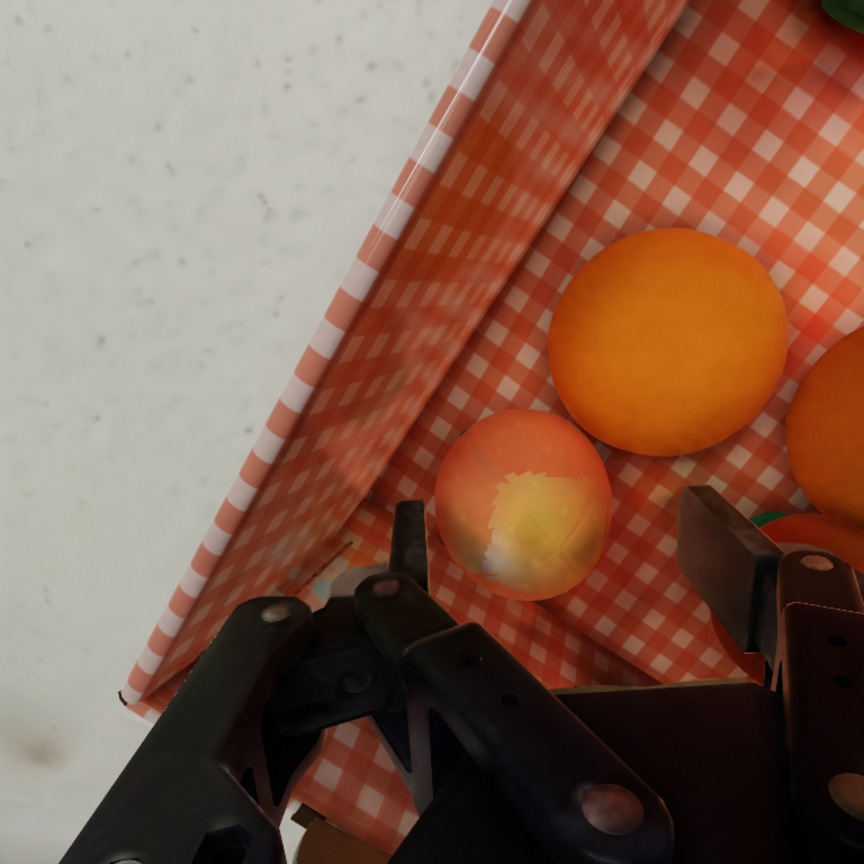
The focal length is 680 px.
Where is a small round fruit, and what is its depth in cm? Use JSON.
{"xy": [518, 465], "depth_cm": 15.5}
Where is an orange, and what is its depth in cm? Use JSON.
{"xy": [650, 304], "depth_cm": 15.1}
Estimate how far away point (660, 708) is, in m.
0.091
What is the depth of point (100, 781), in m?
0.282
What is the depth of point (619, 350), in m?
0.154
